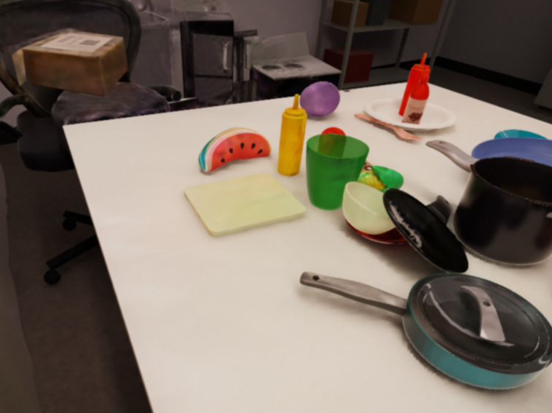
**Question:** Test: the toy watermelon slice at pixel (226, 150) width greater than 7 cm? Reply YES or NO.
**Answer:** NO

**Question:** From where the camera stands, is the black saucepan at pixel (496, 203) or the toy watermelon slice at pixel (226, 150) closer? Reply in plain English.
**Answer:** That would be the black saucepan.

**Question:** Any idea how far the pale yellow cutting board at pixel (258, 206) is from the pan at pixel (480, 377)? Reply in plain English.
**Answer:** Around 30 cm, point to point.

